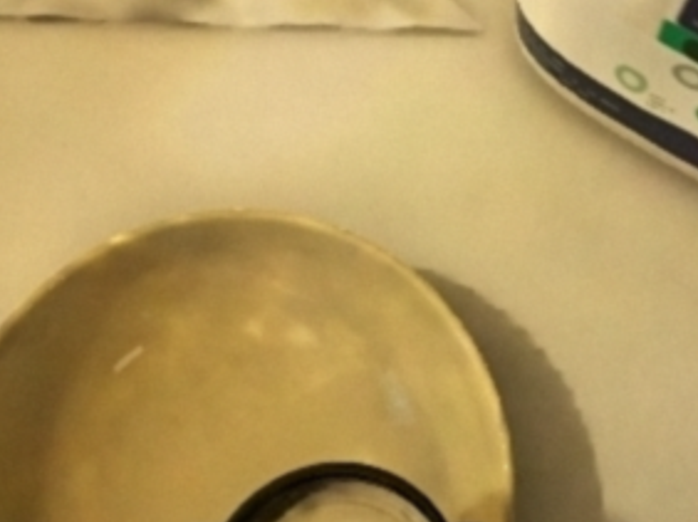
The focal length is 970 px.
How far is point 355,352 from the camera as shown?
28.8 cm

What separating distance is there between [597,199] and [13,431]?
0.185 meters

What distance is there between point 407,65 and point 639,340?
0.119 meters

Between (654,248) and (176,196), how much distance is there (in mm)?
155

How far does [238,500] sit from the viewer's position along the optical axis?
28.8 centimetres

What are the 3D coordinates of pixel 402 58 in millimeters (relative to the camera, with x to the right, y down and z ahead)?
(18, -70, 327)

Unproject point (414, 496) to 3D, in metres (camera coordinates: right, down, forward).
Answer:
(0.013, 0.045, 0.189)

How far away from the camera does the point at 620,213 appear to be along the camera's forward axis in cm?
30.5

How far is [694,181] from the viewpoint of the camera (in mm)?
305

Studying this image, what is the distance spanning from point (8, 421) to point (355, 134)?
13.4cm

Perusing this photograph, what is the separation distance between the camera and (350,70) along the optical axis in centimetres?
32.8

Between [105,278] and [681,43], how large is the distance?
0.547 ft

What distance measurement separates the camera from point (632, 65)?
0.267 m

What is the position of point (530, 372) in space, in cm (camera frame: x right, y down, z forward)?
(5.6, 3.4, 29.4)

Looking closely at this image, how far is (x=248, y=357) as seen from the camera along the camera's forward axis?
29.6 centimetres

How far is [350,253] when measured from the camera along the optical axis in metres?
0.262

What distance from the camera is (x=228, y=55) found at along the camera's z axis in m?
0.334
